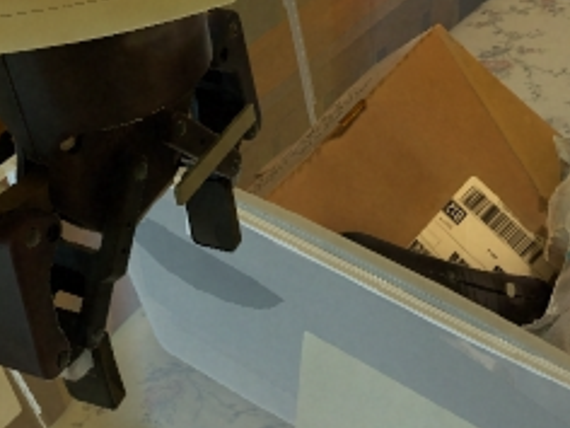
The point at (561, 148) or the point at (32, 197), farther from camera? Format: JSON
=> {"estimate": "point at (561, 148)"}
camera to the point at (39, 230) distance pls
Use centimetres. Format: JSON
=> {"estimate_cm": 29.5}
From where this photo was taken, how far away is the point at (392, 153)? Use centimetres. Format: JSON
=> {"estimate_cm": 75.8}
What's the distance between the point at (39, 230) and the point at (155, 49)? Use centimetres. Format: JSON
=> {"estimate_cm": 6.3}
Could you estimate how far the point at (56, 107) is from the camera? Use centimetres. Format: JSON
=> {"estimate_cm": 29.3}
